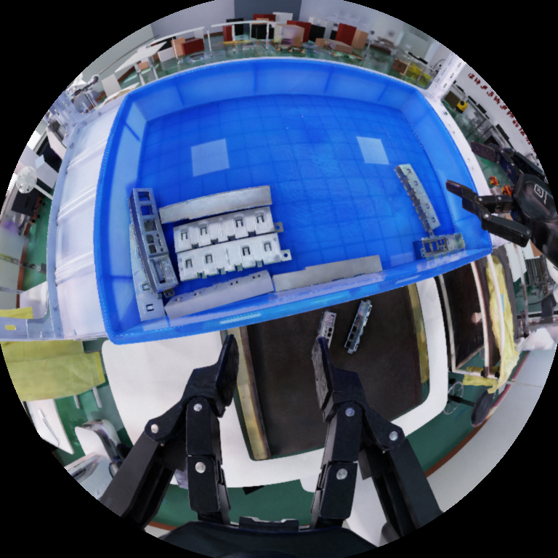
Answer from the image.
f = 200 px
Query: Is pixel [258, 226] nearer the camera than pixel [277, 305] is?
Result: no
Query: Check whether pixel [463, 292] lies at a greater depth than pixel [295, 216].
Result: yes
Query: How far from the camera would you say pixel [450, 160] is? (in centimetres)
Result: 21.3
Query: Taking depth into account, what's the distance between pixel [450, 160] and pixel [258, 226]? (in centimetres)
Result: 36.6
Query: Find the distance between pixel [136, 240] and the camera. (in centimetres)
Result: 17.8
